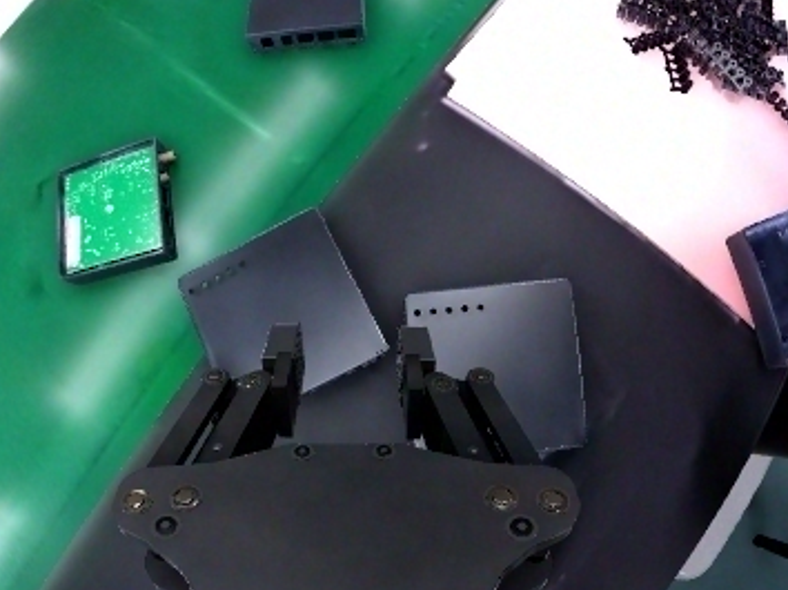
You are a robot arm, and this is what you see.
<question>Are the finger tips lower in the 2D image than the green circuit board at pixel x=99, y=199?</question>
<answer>Yes.</answer>
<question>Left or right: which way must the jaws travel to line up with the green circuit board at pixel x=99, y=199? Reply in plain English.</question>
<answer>To grasp the green circuit board at pixel x=99, y=199, the jaws have to slide left.</answer>
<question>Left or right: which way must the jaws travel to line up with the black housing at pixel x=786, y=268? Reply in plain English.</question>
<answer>To grasp the black housing at pixel x=786, y=268, the jaws have to slide right.</answer>
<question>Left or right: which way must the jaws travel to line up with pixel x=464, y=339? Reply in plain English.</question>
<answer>To grasp pixel x=464, y=339, the jaws have to slide right.</answer>
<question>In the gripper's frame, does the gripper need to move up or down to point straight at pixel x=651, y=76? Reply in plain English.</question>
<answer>For pointing at pixel x=651, y=76, the required vertical shift in the gripper's frame is up.</answer>
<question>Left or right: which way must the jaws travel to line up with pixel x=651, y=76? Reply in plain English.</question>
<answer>To grasp pixel x=651, y=76, the jaws have to slide right.</answer>
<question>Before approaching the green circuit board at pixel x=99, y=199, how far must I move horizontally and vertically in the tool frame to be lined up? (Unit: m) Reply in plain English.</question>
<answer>To line the gripper up with the green circuit board at pixel x=99, y=199 in its own frame, it should move 0.233 metres to the left and 0.050 metres down.</answer>
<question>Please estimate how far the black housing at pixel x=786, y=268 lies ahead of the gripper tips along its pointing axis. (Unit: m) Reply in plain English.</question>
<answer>The approach depth from the fingertips to the black housing at pixel x=786, y=268 is about 0.162 metres.</answer>
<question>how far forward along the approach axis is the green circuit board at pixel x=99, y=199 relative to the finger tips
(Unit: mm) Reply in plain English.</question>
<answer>In the gripper's forward direction, the gap from the tips to the green circuit board at pixel x=99, y=199 measures 280 millimetres.</answer>
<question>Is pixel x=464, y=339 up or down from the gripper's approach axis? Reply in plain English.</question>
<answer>In gripper coordinates, pointing straight at pixel x=464, y=339 requires the gripper to move down.</answer>
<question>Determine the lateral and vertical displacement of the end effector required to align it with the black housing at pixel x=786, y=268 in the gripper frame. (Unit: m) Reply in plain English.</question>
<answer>To line the gripper up with the black housing at pixel x=786, y=268 in its own frame, it should move 0.352 metres to the right and 0.060 metres down.</answer>
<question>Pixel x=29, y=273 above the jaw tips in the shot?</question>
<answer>Yes.</answer>
